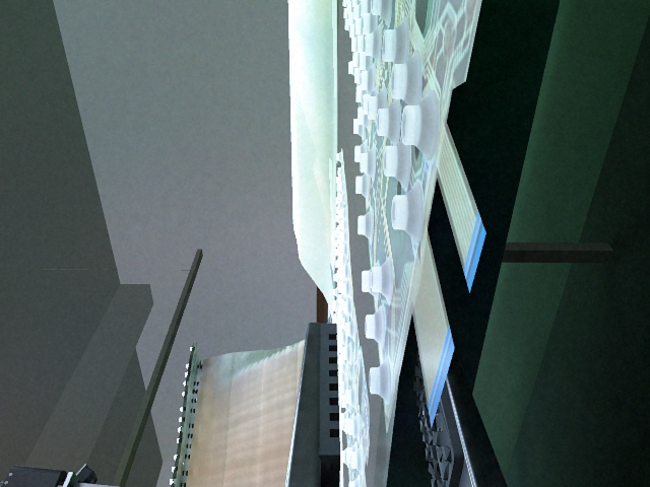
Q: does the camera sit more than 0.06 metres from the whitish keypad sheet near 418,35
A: yes
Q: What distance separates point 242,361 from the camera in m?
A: 0.959
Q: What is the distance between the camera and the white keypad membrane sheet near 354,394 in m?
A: 0.264
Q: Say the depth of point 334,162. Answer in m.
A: 0.634
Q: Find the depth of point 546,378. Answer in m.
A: 1.864
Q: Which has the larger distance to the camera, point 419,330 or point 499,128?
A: point 499,128
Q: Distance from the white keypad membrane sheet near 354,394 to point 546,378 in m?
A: 1.812
